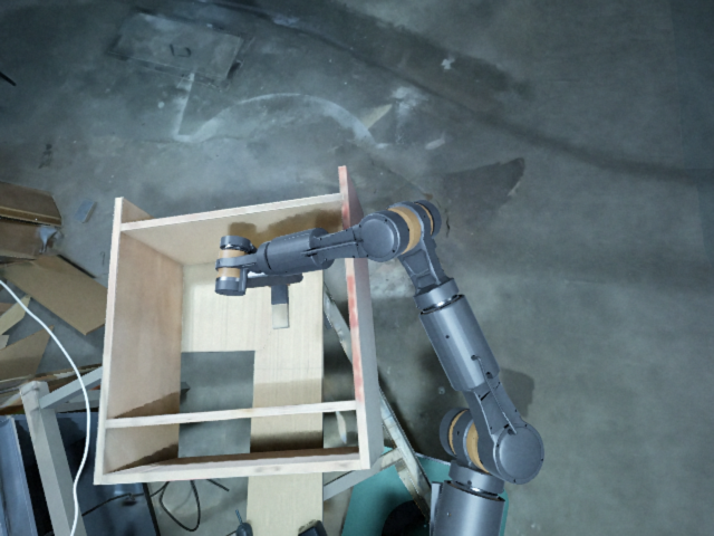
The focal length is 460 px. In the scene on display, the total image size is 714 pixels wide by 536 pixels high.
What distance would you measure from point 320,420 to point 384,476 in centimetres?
55.9

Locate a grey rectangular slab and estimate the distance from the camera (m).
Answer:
[212,66], 2.552 m

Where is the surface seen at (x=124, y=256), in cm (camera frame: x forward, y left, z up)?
(103.6, 52.5, 2.6)

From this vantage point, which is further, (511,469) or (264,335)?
(264,335)

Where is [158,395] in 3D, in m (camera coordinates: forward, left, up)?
(1.106, 0.477, -0.308)

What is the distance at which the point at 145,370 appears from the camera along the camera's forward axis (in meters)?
1.065

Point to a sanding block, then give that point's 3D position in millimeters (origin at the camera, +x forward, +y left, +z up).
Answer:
(280, 303), at (1045, 174, -80)

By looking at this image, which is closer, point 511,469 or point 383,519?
point 511,469

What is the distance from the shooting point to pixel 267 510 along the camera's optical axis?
1.094 m

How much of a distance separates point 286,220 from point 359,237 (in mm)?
475

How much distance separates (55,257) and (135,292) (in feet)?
4.909

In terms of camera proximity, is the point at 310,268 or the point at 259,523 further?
the point at 259,523

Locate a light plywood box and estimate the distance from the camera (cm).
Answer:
(147, 457), 103.7 cm

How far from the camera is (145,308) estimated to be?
109.3cm

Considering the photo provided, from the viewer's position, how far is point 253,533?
108.5 centimetres

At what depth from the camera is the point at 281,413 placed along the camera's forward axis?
2.856 feet

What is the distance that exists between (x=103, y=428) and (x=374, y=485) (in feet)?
3.082

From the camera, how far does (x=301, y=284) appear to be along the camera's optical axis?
1235 millimetres

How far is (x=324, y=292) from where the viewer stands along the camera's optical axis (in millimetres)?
1248

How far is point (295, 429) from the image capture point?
3.725 feet
